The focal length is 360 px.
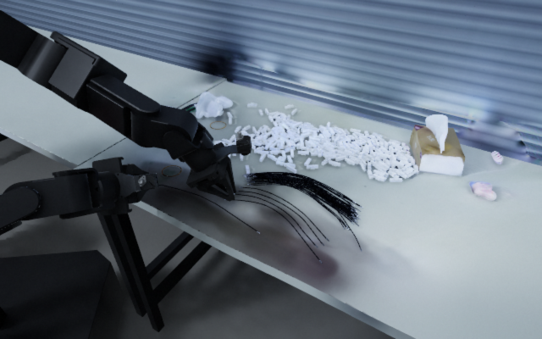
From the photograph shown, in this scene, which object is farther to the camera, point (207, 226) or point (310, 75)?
point (310, 75)

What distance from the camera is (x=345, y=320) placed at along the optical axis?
133.4 cm

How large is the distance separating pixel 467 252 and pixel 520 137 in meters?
0.472

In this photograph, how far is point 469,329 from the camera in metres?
0.539

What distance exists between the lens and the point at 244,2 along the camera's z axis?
1152 mm

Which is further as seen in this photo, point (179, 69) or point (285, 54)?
point (179, 69)

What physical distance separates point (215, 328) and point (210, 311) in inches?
2.85

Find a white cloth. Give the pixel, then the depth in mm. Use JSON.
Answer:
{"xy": [213, 107], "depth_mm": 1033}

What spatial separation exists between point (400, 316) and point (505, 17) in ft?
2.366

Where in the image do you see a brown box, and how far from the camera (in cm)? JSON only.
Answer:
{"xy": [438, 151], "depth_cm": 82.3}

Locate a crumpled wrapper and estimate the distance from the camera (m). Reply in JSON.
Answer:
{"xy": [477, 189], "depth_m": 0.778}

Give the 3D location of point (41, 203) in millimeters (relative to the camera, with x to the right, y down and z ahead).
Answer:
(-343, 51, 534)

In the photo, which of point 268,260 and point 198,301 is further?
point 198,301

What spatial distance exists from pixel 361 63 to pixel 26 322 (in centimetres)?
125.4

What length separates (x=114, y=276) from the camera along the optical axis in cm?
126.7

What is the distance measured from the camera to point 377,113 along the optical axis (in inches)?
43.71

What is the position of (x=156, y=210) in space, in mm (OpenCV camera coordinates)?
(-239, 86, 747)

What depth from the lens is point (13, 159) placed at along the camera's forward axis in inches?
83.55

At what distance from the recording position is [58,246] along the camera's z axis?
5.266ft

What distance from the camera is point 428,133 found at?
2.886 feet
